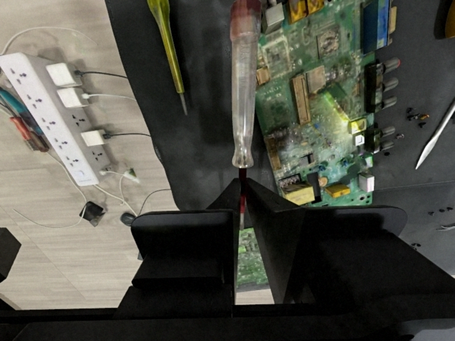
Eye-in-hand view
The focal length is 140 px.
> What translation, sideways and vertical only, points the jaws at the yellow screwdriver located at (162,5)? No need to be exact.
left 5 centimeters; up 12 centimeters
> Estimate depth: the yellow screwdriver located at (162,5). No need to be exact.
about 9 centimeters
